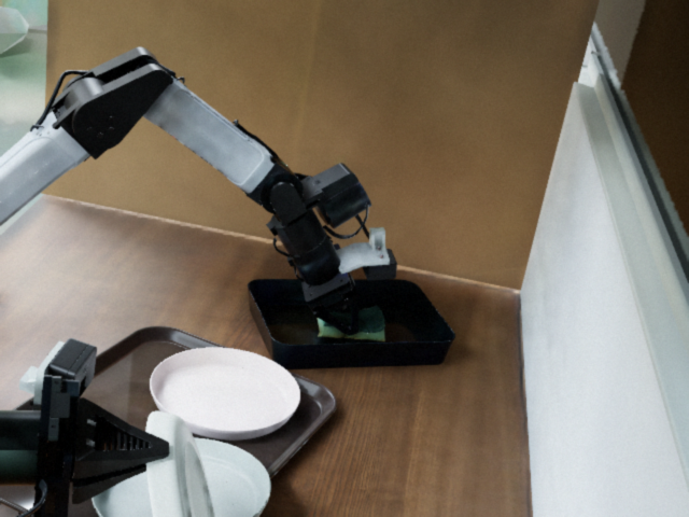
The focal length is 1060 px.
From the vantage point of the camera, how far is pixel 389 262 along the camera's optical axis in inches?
56.07

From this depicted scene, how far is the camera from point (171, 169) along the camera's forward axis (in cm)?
174.7

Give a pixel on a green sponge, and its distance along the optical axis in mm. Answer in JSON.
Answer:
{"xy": [375, 327], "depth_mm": 1490}

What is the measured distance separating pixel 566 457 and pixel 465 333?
51.2 centimetres

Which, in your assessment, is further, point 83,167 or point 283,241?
point 83,167

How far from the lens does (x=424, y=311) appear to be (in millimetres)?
1569

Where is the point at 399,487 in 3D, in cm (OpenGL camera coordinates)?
(6.4, -26.3, -122.1)

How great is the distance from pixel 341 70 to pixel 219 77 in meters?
0.196

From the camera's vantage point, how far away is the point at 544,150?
5.428 feet

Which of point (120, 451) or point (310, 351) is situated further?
point (310, 351)

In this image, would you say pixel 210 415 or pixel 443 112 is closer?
pixel 210 415

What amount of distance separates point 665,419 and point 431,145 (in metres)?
0.969

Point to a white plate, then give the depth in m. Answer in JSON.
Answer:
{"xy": [214, 406], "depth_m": 1.296}

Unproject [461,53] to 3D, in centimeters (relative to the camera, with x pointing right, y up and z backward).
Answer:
(17.7, 31.1, -161.0)

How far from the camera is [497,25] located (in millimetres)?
1584

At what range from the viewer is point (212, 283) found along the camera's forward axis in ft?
5.252

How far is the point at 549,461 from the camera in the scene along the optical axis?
1.177m

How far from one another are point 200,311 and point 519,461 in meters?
0.501

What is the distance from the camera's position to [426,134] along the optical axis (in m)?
1.669
